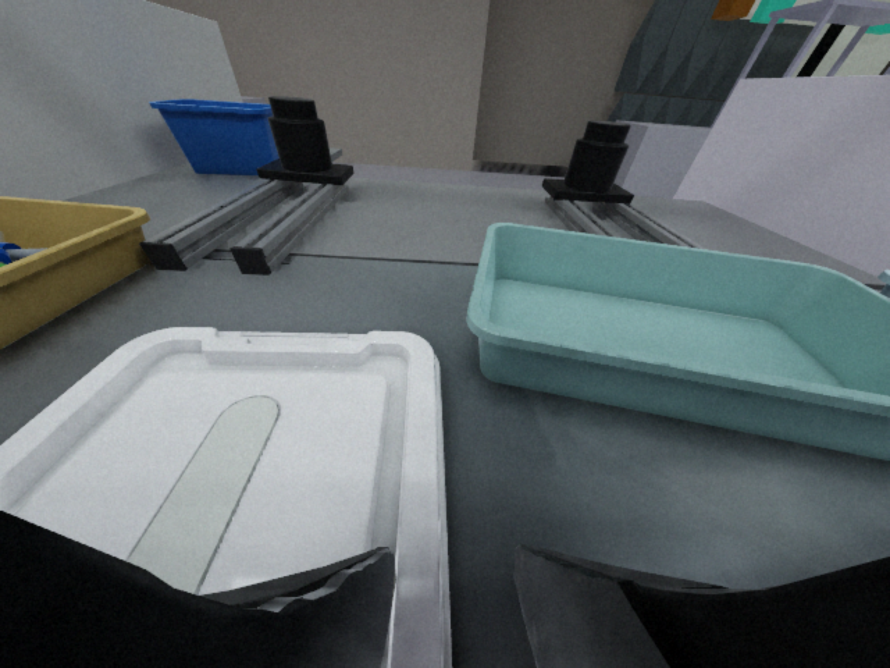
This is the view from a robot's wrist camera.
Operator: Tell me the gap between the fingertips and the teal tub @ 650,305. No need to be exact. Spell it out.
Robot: Thirty-three centimetres.
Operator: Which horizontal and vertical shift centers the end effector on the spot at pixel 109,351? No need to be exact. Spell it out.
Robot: Left by twenty-six centimetres, up by three centimetres.
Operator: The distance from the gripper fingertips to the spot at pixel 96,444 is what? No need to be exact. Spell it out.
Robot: Nineteen centimetres.
